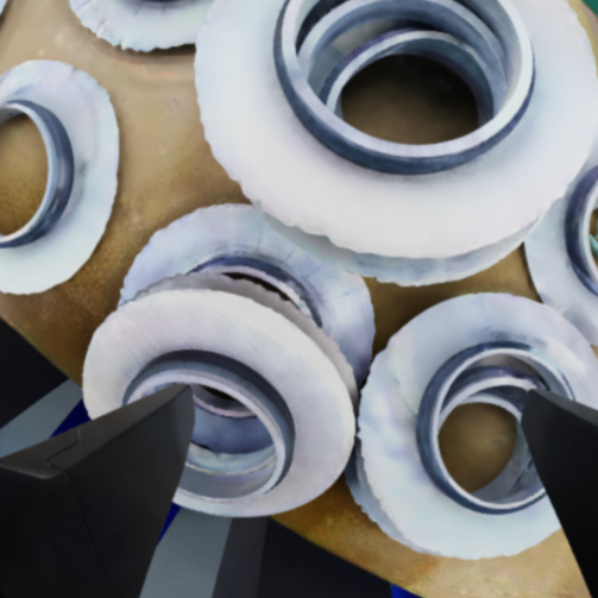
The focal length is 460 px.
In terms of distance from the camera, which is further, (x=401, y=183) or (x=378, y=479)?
(x=378, y=479)

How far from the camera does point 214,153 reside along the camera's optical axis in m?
0.12

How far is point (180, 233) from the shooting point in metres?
0.18

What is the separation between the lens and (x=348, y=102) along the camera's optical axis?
17.3cm

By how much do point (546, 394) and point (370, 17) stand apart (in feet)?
0.39

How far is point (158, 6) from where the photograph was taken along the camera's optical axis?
0.16 m

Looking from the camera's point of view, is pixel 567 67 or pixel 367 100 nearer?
pixel 567 67

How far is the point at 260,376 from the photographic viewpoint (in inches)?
6.12

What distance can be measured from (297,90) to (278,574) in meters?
0.36

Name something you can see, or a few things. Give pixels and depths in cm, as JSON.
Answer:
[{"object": "white ring", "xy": [279, 370], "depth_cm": 15.5}]

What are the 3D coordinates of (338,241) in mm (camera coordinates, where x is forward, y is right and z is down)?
(117, 10, -15)

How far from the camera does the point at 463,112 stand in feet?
0.56

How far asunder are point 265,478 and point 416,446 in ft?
0.20

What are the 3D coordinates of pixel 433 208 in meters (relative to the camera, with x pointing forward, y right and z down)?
(0.114, 0.034, -0.024)

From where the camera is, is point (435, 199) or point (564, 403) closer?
point (564, 403)

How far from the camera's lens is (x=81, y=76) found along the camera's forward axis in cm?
17.3

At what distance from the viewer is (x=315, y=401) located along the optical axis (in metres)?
0.16

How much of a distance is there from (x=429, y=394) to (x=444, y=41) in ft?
0.40
